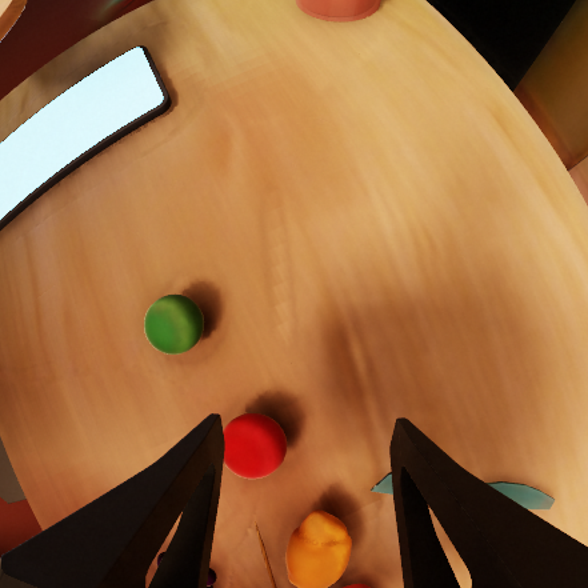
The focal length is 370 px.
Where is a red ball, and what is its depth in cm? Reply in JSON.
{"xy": [247, 432], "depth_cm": 14.8}
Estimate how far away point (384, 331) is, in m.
0.176
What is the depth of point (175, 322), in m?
0.151
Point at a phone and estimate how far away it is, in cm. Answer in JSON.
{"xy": [48, 152], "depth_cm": 17.8}
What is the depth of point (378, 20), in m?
0.189
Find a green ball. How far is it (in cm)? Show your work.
Position in the image: (184, 322)
Opposite edges: (174, 295), (174, 354)
Size in pixels = 354 - 295 = 59 px
True size: about 2.6 cm
Distance from the camera = focal length * true size / size in pixels = 370 * 2.6 / 59 = 16.3 cm
